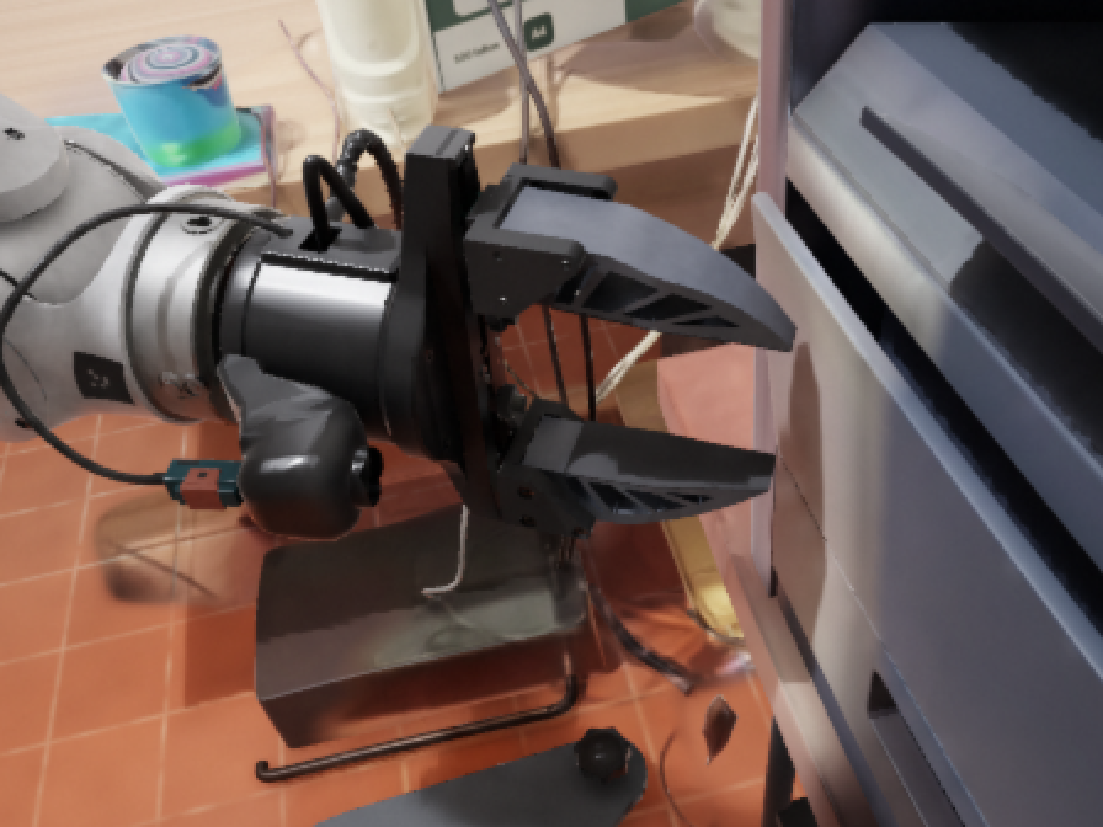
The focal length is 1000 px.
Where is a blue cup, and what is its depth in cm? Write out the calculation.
Location: (208, 119)
Opposite edges: (155, 39), (187, 167)
Span in the image = √((187 - 155)² + (167 - 39)²) = 132 px
Actual span ≈ 9.9 cm
Distance = focal length × actual span / span in the image = 1000 × 9.9 / 132 = 75.0 cm
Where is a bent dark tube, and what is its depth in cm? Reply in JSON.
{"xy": [537, 715], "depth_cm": 125.5}
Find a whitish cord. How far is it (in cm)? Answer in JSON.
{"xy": [727, 215], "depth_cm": 81.6}
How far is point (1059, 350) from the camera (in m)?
0.195
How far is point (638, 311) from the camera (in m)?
0.278
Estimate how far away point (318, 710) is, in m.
1.221
